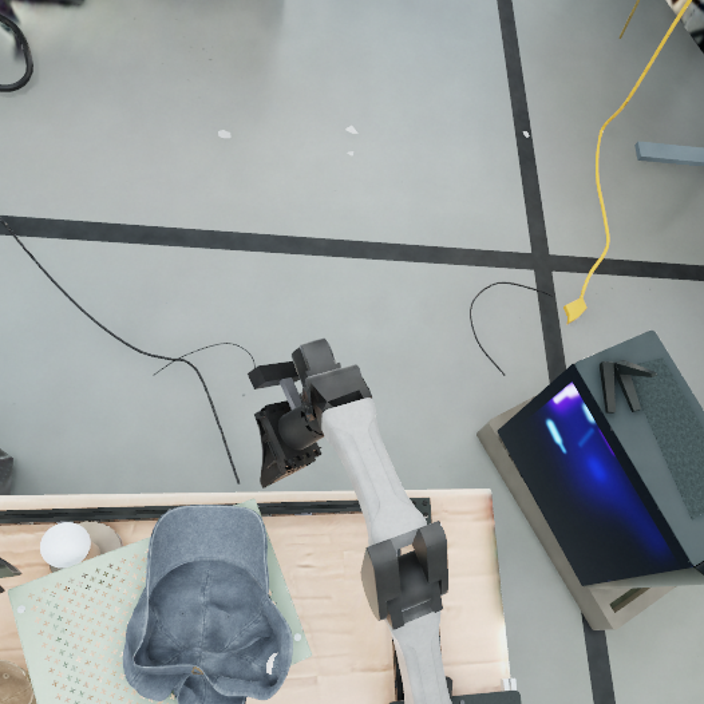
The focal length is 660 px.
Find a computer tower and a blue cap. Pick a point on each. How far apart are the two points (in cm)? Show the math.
Computer tower: pixel (593, 491), depth ~ 164.9 cm
Blue cap: pixel (210, 619), depth ~ 86.5 cm
Difference across the image ~ 70.8 cm
Depth difference = 164.9 - 86.5 = 78.4 cm
Distance = sqrt(difference across the image**2 + depth difference**2) = sqrt(70.8**2 + 78.4**2) = 105.6 cm
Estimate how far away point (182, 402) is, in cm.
196.8
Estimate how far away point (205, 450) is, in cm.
193.6
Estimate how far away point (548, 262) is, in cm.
242.8
